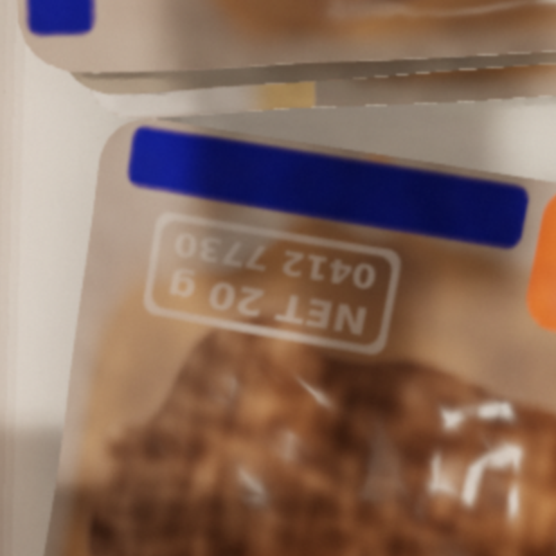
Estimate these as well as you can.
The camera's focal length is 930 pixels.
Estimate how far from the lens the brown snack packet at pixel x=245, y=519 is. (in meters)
0.124 meters

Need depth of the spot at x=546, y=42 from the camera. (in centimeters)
10.6 centimeters

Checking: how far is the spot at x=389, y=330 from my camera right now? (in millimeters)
123 millimeters

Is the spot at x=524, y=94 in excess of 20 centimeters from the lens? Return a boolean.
false

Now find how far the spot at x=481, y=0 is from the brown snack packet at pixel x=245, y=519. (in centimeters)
7.1 centimeters

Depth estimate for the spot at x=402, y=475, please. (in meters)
0.121 meters

